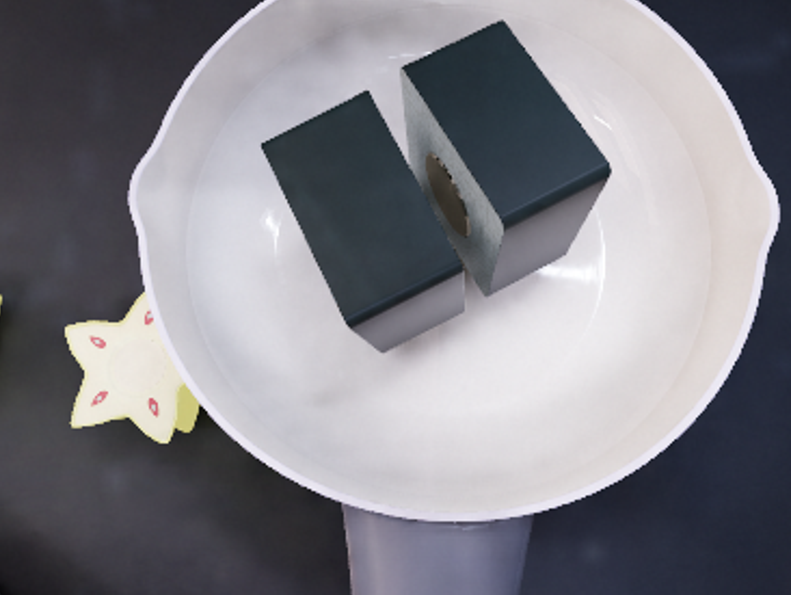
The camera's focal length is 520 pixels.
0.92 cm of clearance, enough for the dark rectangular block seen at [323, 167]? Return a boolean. False
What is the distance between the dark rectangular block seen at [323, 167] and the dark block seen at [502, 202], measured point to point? Approx. 3.1 cm
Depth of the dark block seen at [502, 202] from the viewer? Approx. 8.5 cm
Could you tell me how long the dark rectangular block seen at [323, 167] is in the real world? Approx. 4.6 cm
